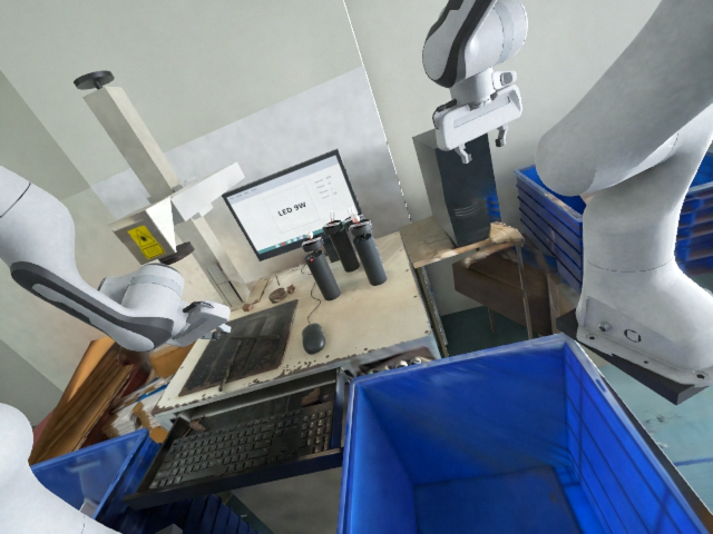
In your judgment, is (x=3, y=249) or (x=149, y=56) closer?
(x=3, y=249)

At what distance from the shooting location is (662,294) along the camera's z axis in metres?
0.463

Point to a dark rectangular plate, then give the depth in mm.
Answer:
(254, 325), 1048 mm

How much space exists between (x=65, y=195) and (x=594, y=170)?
216.9 centimetres

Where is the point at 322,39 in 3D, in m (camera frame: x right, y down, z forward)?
(-0.121, -0.811, 1.123)

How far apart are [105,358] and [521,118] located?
8.433 ft

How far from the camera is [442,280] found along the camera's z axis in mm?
1879

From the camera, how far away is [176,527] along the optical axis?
539 mm

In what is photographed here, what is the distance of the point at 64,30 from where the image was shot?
1.147 metres

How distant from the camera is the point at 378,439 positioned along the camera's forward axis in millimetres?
730

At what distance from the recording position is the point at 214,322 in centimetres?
76.3

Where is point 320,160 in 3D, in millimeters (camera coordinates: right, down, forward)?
(-120, -353, 1049)

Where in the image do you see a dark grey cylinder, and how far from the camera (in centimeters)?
[364, 243], 92.5 centimeters

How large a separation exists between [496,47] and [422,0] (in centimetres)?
99.4

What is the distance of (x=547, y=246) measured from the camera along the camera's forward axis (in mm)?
1290

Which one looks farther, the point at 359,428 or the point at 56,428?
the point at 56,428

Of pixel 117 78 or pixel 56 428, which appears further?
pixel 56 428

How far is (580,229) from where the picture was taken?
3.168 ft

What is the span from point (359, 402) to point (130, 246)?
0.640 m
